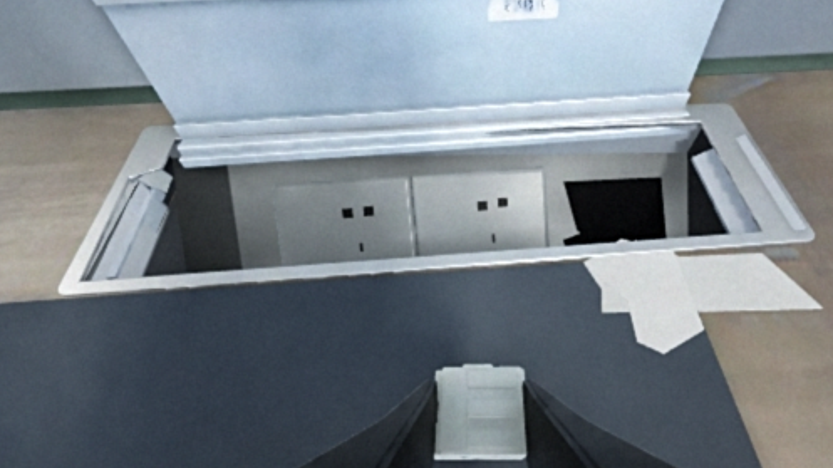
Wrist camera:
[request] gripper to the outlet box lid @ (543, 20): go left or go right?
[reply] right
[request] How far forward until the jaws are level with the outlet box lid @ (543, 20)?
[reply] 172 mm
